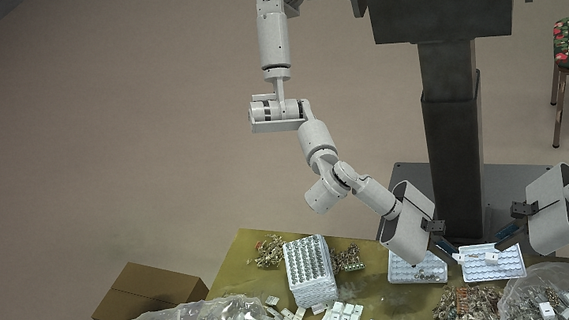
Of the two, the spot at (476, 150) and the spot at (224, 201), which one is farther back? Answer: the spot at (224, 201)
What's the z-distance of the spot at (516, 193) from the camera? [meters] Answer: about 1.76 m
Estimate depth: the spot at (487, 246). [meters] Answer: about 1.16 m
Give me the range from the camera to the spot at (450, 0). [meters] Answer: about 1.10 m
